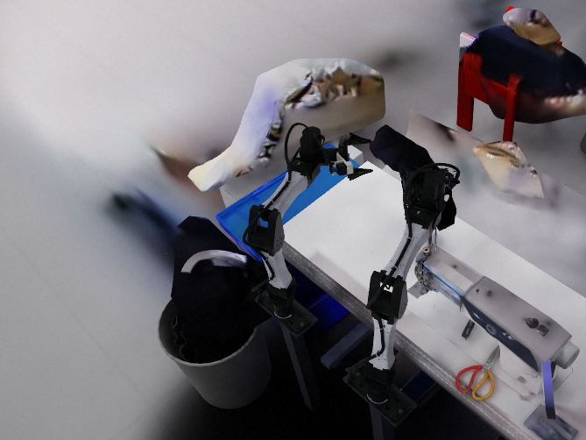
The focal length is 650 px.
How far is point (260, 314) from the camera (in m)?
2.468
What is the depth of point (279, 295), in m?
2.116
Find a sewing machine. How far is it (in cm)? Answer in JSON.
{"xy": [531, 344], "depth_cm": 176.9}
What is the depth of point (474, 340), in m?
2.055
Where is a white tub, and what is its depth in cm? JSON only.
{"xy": [226, 392], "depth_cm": 267.7}
